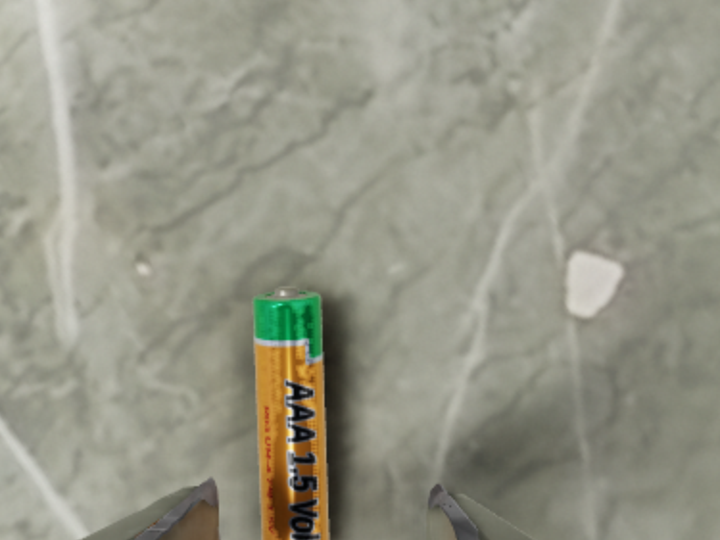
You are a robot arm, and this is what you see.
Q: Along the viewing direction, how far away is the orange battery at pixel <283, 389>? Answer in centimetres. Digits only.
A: 14.4
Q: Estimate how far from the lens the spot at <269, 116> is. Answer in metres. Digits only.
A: 0.149
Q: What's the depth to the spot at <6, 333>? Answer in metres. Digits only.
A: 0.153
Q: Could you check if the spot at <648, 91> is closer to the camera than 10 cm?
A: no
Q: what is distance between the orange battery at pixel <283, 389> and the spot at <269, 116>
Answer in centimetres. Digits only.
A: 4.1
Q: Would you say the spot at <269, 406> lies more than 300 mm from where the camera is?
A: no
